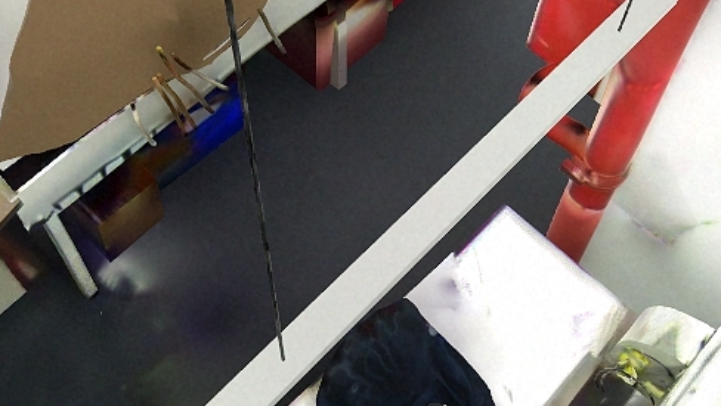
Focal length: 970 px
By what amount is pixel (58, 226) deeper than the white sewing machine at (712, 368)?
0.96 metres
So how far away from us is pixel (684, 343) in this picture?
2.45 metres
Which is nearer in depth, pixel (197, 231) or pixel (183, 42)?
pixel (183, 42)
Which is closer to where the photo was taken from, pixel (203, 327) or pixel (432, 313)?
pixel (432, 313)
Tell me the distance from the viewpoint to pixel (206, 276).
3.88 metres
